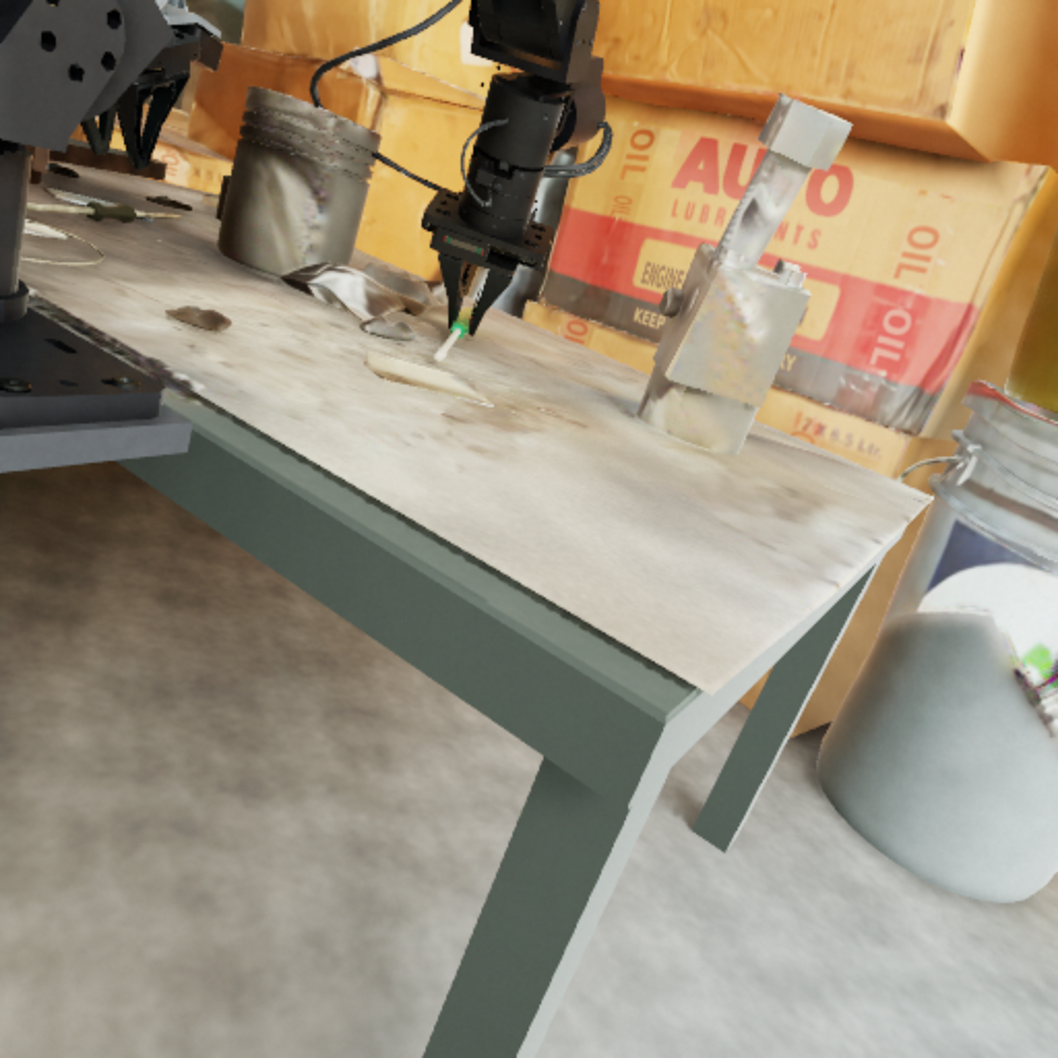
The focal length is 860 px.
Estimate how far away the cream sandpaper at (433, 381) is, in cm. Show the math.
True size ~ 8.2 cm
Opposite edges: (363, 362), (485, 396)
Size in the image = sqrt((485 - 363)**2 + (396 - 362)**2) = 127 px
Distance from the camera = focal length * true size / size in the image = 860 * 8.2 / 127 = 55.5 cm
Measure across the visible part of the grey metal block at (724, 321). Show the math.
True size ~ 23.8 cm
Opposite edges: (673, 437), (819, 109)
Size in the image = sqrt((819 - 673)**2 + (437 - 109)**2) = 359 px
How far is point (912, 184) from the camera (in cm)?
103.7
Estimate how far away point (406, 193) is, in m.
1.481
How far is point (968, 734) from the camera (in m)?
0.910
